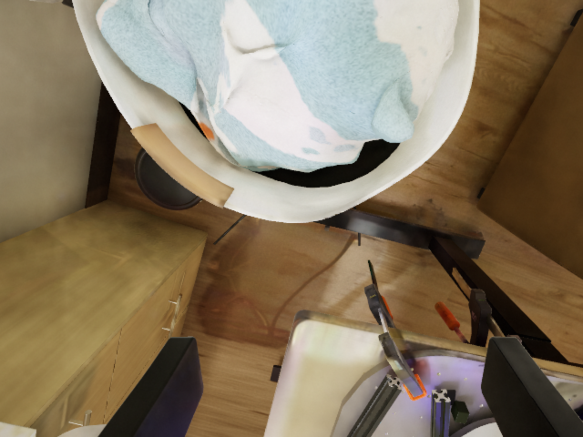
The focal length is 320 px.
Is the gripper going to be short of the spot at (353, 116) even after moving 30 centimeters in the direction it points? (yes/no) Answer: no
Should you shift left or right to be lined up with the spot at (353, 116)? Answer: right
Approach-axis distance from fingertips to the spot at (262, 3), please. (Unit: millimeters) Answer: 238 millimeters
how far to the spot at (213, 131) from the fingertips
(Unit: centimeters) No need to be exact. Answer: 38 centimeters
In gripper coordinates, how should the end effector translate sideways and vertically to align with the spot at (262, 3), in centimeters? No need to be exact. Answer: 7 centimeters to the left, 17 centimeters up
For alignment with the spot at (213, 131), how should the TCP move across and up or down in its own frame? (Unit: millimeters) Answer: 165 millimeters to the left, 51 millimeters up
